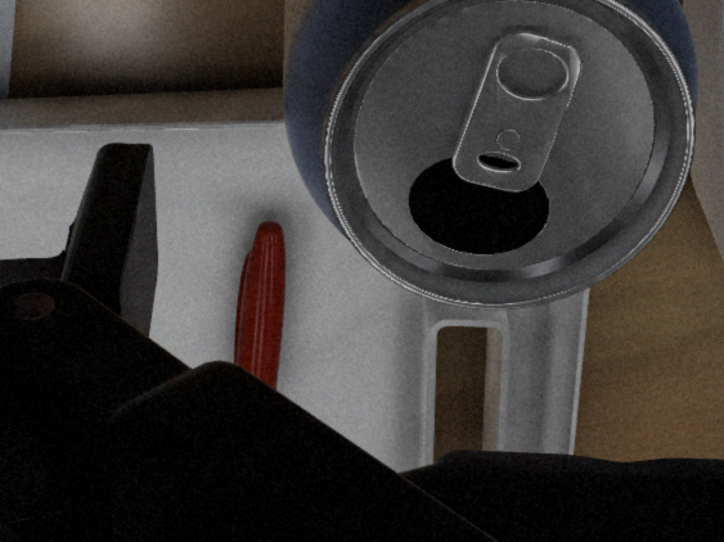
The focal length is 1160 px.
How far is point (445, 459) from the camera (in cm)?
9.8
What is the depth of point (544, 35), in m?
0.165
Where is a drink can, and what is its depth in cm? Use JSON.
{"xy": [426, 105], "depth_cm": 17.1}
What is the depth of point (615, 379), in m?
0.336
